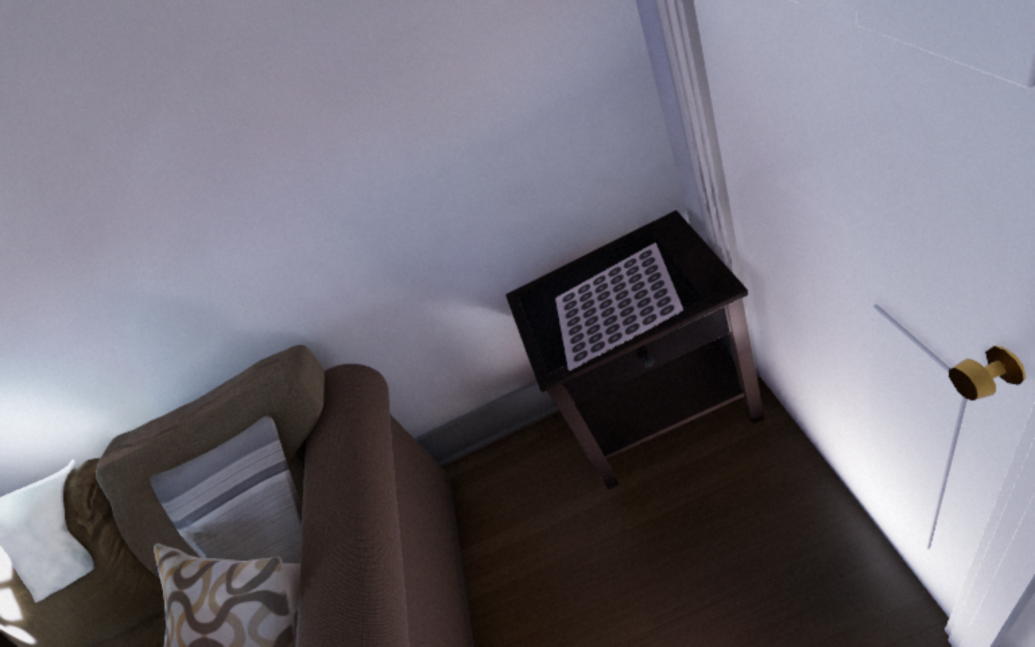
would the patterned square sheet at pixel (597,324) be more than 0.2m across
yes
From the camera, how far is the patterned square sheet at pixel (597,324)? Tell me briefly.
1.51m or so.
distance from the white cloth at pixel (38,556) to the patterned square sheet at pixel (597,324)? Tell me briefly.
Roughly 1.61m.
